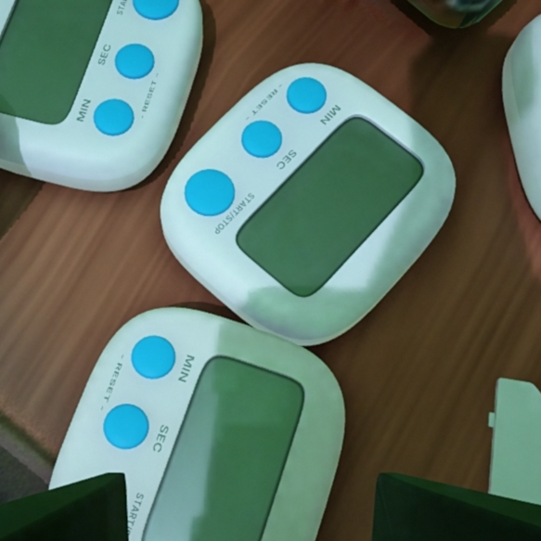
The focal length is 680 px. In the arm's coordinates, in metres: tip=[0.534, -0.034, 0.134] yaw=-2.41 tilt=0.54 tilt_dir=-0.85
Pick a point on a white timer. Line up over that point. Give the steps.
White timer: pixel (210, 490)
Spot straight below the gripper: (235, 521)
Gap right in the image ≈ -0.006 m
Gap up in the image ≈ 0.007 m
Image right, in the arm's axes = (cos(yaw), sin(yaw)) = (cos(-2.41), sin(-2.41)) = (-0.744, -0.668)
Image up, in the arm's axes = (-sin(yaw), cos(yaw)) = (0.668, -0.744)
Move = gap right × image right + gap up × image up = -0.006 × (-0.744, -0.668) + 0.007 × (0.668, -0.744) = (0.009, -0.001) m
Goal = tip + move = (0.534, -0.034) + (0.009, -0.001) = (0.543, -0.035) m
Distance to move = √(0.009² + (-0.001)²) = 0.009 m
Lined up before moving (within 0.02 m)? 0.009 < 0.02, so yes
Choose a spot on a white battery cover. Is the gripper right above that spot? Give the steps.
White battery cover: pixel (522, 434)
Spot straight below the gripper: (235, 521)
Gap right in the image ≈ 0.079 m
Gap up in the image ≈ 0.022 m
Image right, in the arm's axes = (cos(yaw), sin(yaw)) = (cos(-2.41), sin(-2.41)) = (-0.744, -0.668)
Image up, in the arm's axes = (-sin(yaw), cos(yaw)) = (0.668, -0.744)
Move = gap right × image right + gap up × image up = 0.079 × (-0.744, -0.668) + 0.022 × (0.668, -0.744) = (-0.044, -0.069) m
Goal = tip + move = (0.534, -0.034) + (-0.044, -0.069) = (0.490, -0.103) m
Distance to move = √((-0.044)² + (-0.069)²) = 0.082 m
Lined up (within 0.02 m)? 0.082 ≥ 0.02, so no
